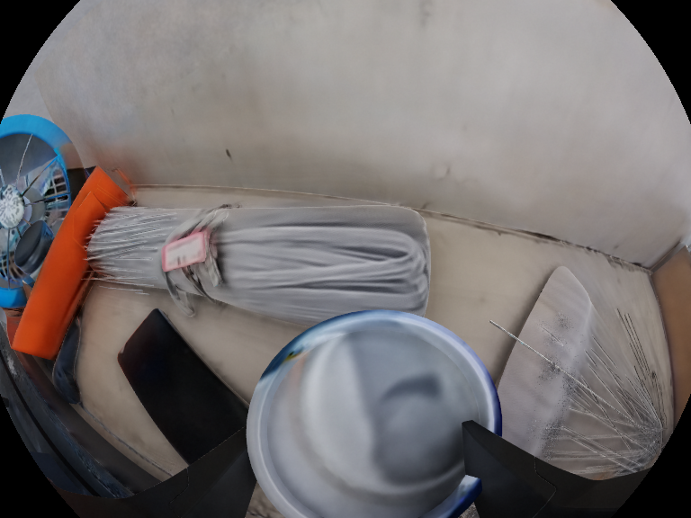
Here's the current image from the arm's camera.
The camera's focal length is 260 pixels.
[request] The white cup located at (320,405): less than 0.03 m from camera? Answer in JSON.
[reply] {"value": false}
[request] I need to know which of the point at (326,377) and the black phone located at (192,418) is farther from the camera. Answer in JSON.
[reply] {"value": "black phone located at (192,418)"}
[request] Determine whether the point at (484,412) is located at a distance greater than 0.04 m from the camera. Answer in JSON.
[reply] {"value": true}
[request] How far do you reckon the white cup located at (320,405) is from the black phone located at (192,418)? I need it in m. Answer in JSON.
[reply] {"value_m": 0.141}
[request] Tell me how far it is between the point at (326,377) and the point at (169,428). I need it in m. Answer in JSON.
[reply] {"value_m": 0.165}
